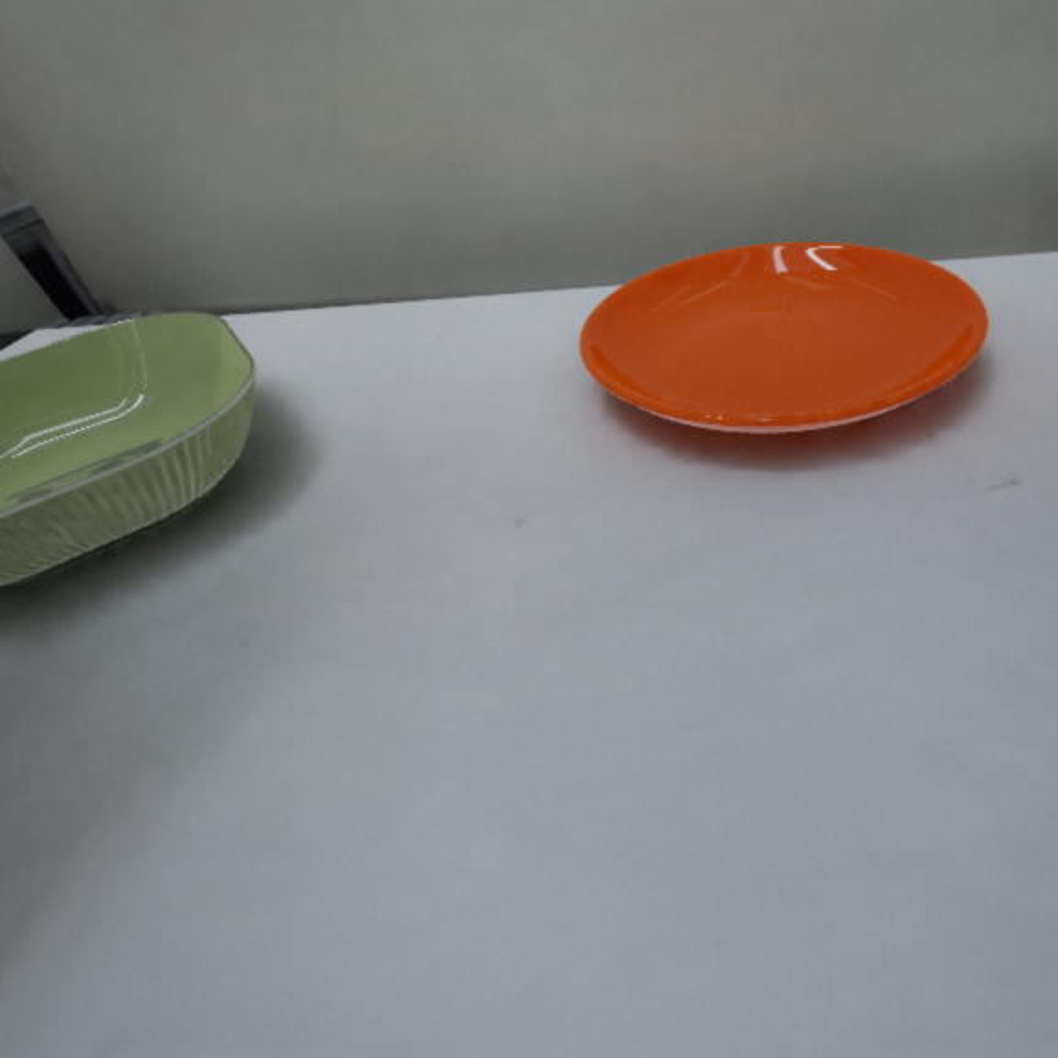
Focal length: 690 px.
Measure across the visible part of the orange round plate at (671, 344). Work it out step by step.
True span ≈ 14.9 cm
Edge pixels: (578, 348), (987, 325)
Span in pixels = √((987 − 578)² + (348 − 325)²) = 410 px
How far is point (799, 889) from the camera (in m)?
0.13
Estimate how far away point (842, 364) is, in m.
0.26
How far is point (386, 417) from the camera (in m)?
0.29
